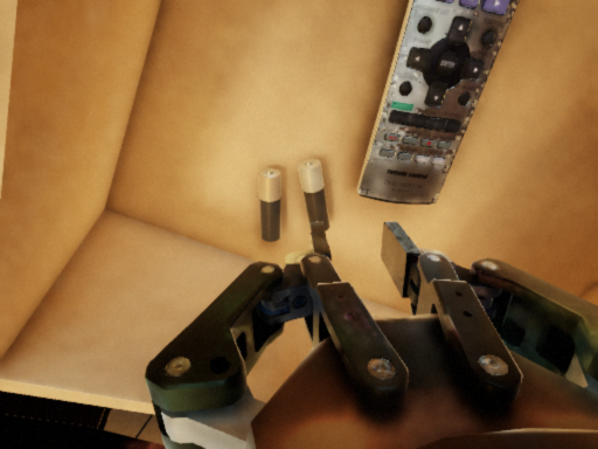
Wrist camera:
1. Is the surface at <416, 32> more distant from the camera than 400 millimetres? Return a boolean.
false
2. What's the depth to the battery located at <271, 180>? Tell me briefly.
The depth at the battery located at <271, 180> is 197 millimetres.
3. Calculate the distance from the grey remote control located at <458, 62> to the battery located at <271, 180>. Answer in a sentence.
The grey remote control located at <458, 62> and the battery located at <271, 180> are 113 millimetres apart.
